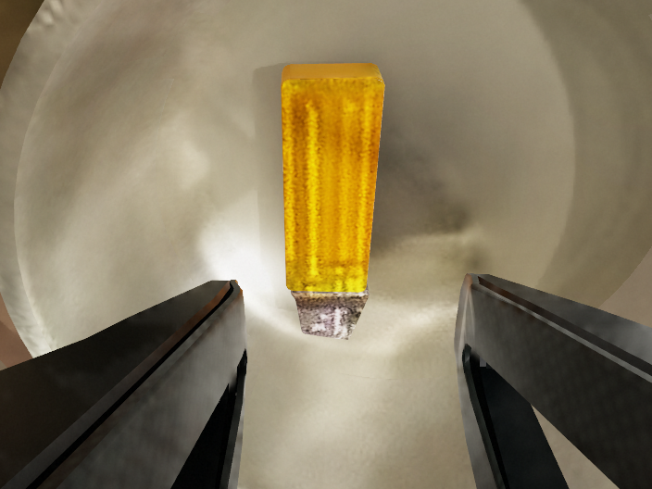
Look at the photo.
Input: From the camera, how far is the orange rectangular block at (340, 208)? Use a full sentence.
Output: The camera is separated from the orange rectangular block at (340, 208) by 0.140 m.
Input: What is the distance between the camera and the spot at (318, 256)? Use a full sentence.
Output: From the lens, the spot at (318, 256) is about 0.148 m away.
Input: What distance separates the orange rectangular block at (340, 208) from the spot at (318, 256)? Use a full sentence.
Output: The distance from the orange rectangular block at (340, 208) to the spot at (318, 256) is 0.016 m.
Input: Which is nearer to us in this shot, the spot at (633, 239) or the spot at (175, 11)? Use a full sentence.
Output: The spot at (633, 239) and the spot at (175, 11) differ in depth, and the closer of them is the spot at (175, 11).
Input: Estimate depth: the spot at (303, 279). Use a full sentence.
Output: The spot at (303, 279) lies at roughly 0.153 m from the camera.
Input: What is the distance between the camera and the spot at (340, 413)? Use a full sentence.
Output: In this image, the depth of the spot at (340, 413) is roughly 0.177 m.
